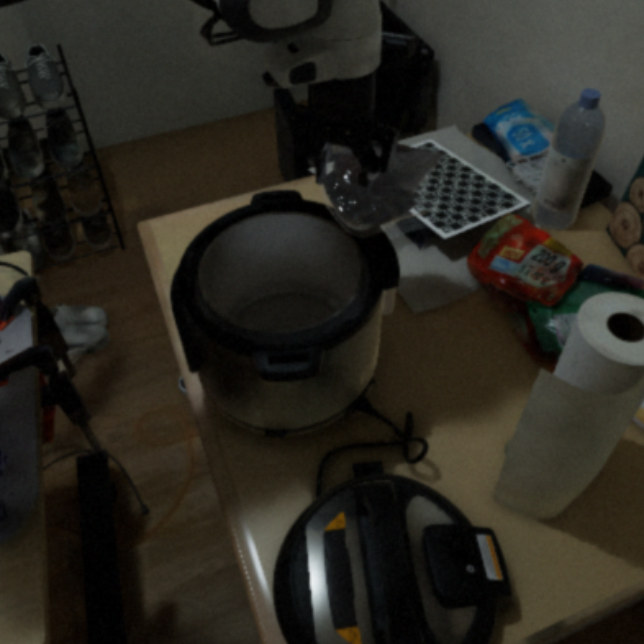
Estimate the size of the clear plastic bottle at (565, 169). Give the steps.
Physical span ≈ 26.9 cm
Opposite edges: (547, 227), (593, 88)
Span in pixels = √((593 − 547)² + (227 − 88)²) = 146 px
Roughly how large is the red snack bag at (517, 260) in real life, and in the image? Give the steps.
Physical span ≈ 16.8 cm
Opposite edges: (483, 237), (565, 292)
Span in pixels = √((565 − 483)² + (292 − 237)²) = 99 px
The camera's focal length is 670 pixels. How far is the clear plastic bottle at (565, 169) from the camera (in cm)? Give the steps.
Depth = focal length × physical span ÷ span in pixels = 670 × 26.9 ÷ 146 = 123.4 cm
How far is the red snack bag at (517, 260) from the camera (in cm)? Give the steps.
Depth = focal length × physical span ÷ span in pixels = 670 × 16.8 ÷ 99 = 113.7 cm
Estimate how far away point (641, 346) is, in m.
0.72
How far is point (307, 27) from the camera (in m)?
0.68
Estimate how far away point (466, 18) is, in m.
1.66
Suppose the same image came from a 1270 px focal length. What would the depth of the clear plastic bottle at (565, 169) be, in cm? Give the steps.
Depth = focal length × physical span ÷ span in pixels = 1270 × 26.9 ÷ 146 = 234.0 cm
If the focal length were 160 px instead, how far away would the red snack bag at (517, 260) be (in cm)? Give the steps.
Depth = focal length × physical span ÷ span in pixels = 160 × 16.8 ÷ 99 = 27.2 cm
